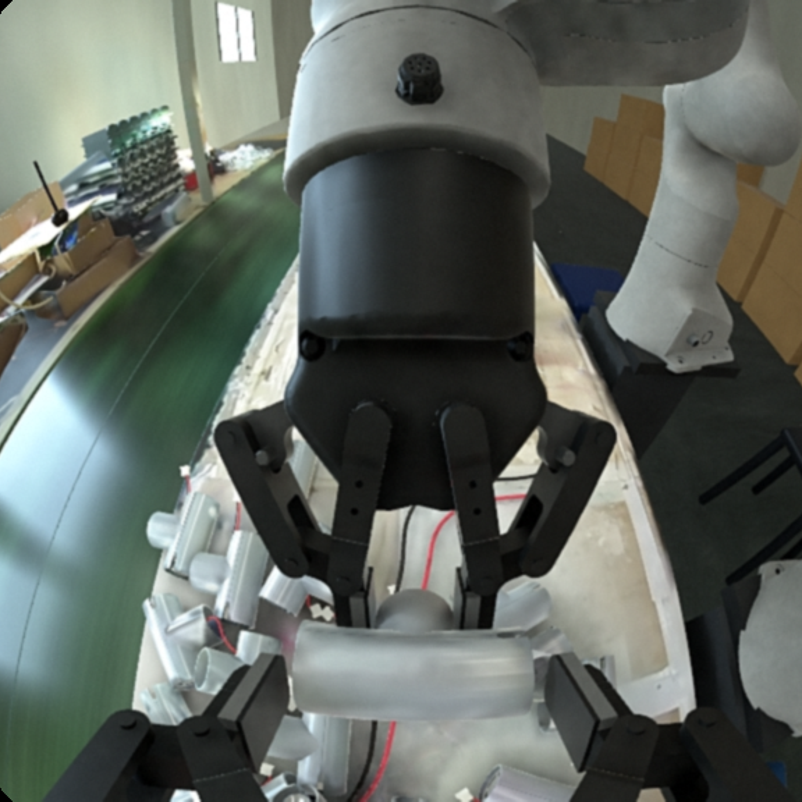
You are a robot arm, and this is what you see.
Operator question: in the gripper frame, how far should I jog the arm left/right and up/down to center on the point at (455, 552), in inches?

right by 1.3 in; down by 0.9 in

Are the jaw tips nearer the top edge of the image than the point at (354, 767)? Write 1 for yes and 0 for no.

1

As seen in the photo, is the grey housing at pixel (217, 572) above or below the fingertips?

above

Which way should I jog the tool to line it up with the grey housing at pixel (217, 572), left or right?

left

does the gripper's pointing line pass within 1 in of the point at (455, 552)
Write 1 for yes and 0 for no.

0

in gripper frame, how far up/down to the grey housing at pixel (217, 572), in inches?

down by 1.2 in

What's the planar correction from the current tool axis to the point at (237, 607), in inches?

left by 5.0 in; down by 2.0 in

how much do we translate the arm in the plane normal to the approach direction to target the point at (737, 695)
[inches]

right by 11.0 in; down by 6.4 in

